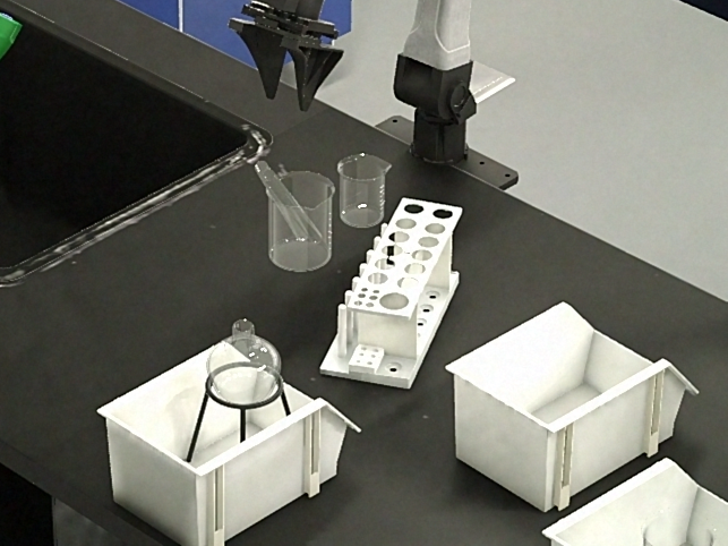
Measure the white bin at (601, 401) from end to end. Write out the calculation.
Actual span: about 22.6 cm
Endpoints: (463, 462), (640, 355)
Apparent span = sqrt((640 - 463)^2 + (462 - 355)^2) = 207 px
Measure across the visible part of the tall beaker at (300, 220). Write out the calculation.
Actual span: about 11.4 cm
Endpoints: (300, 171), (300, 271)
Apparent span = 271 - 171 = 100 px
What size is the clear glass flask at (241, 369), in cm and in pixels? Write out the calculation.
Actual span: about 7.3 cm
Endpoints: (217, 394), (269, 342)
Apparent span = sqrt((269 - 217)^2 + (394 - 342)^2) = 74 px
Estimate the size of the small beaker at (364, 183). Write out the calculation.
Actual span: about 8.5 cm
Endpoints: (364, 154), (364, 227)
Apparent span = 227 - 154 = 73 px
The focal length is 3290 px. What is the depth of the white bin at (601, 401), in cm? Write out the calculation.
Depth = focal length * actual span / apparent span = 3290 * 22.6 / 207 = 359.2 cm
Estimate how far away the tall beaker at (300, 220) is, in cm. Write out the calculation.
Depth = focal length * actual span / apparent span = 3290 * 11.4 / 100 = 375.1 cm
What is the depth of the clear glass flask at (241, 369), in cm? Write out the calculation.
Depth = focal length * actual span / apparent span = 3290 * 7.3 / 74 = 324.6 cm
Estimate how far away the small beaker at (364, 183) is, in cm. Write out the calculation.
Depth = focal length * actual span / apparent span = 3290 * 8.5 / 73 = 383.1 cm
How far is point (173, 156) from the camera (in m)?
4.061
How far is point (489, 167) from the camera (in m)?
3.899
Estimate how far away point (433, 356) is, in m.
3.561
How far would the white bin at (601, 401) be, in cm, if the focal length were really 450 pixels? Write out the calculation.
Depth = focal length * actual span / apparent span = 450 * 22.6 / 207 = 49.1 cm
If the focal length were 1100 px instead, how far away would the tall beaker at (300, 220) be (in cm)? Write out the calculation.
Depth = focal length * actual span / apparent span = 1100 * 11.4 / 100 = 125.4 cm
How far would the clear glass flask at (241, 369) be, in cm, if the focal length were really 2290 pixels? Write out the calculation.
Depth = focal length * actual span / apparent span = 2290 * 7.3 / 74 = 225.9 cm
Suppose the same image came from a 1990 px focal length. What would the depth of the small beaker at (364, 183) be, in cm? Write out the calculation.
Depth = focal length * actual span / apparent span = 1990 * 8.5 / 73 = 231.7 cm
